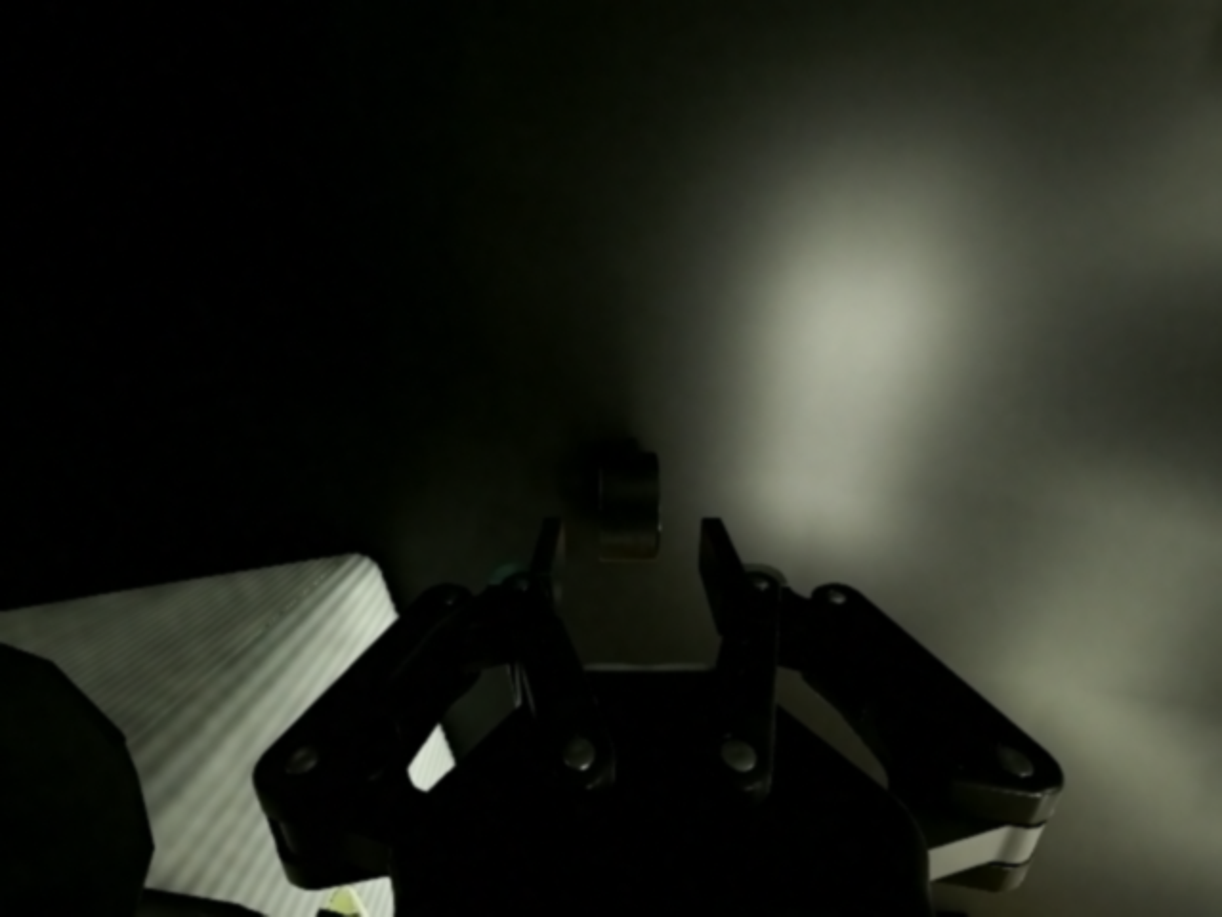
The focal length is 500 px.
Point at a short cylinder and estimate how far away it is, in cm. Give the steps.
Location: (636, 490)
Endpoints: (630, 453), (630, 561)
Span in pixels = 561 - 453 = 108 px
Actual span ≈ 4.5 cm
Depth = focal length × actual span / span in pixels = 500 × 4.5 / 108 = 20.8 cm
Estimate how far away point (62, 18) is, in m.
0.183
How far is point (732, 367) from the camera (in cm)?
22.6
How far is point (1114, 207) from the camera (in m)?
0.205
